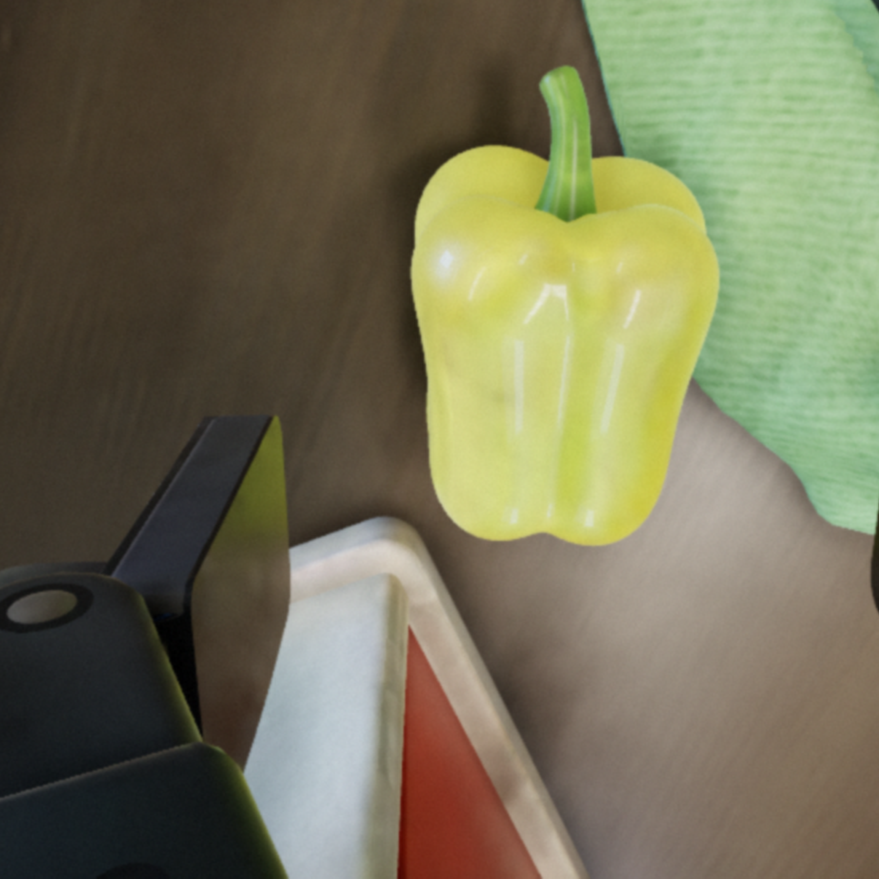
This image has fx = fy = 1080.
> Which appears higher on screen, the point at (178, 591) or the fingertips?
The fingertips
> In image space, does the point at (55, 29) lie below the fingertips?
No
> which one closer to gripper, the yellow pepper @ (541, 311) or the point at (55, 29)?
The yellow pepper @ (541, 311)
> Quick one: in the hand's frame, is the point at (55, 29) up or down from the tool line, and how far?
Up by 48 mm
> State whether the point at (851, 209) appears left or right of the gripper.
Right
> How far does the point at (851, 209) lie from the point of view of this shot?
~180 mm
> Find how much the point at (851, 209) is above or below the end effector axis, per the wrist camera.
Up by 19 mm
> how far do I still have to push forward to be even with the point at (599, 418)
~38 mm
